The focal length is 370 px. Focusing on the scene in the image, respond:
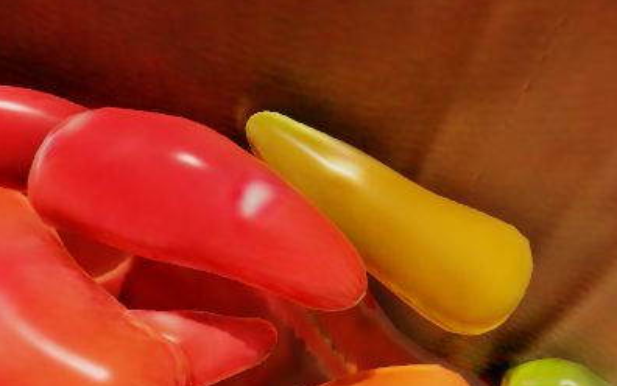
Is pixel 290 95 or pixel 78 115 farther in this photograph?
pixel 290 95

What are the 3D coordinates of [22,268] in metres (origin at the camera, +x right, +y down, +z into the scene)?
(-0.057, 0.015, 0.066)

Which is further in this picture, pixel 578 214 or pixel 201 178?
pixel 578 214

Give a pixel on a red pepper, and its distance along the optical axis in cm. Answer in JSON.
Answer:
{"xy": [133, 167], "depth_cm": 7.2}

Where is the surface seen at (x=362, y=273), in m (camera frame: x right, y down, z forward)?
(0.009, 0.015, 0.068)

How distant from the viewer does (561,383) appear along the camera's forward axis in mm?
106

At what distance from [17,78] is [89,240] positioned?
0.184 feet

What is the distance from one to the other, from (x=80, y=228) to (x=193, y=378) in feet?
0.138

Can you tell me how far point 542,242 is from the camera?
0.108 m

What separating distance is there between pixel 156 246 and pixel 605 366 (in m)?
0.121

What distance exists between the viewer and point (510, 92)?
9.6 cm

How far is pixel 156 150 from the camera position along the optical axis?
72 millimetres

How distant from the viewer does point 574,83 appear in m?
0.091

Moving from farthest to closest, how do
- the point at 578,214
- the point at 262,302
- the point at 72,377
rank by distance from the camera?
the point at 262,302 > the point at 578,214 > the point at 72,377

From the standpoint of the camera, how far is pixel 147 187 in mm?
70

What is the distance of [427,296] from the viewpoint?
3.30 inches

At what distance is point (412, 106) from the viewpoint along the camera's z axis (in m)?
0.105

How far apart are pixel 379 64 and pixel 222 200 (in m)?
0.058
